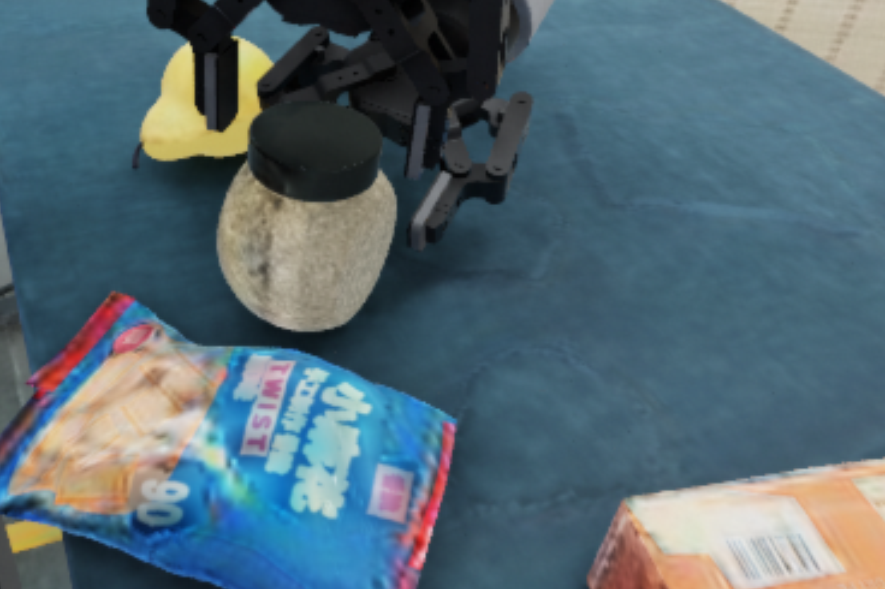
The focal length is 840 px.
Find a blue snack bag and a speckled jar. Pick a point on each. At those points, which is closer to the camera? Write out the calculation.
Blue snack bag: pixel (220, 503), depth ≈ 29.1 cm
Speckled jar: pixel (318, 260), depth ≈ 36.9 cm
Comparison: 29.1 < 36.9
Answer: blue snack bag
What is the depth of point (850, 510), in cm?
30.2
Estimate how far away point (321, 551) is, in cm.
29.0
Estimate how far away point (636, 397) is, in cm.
40.6
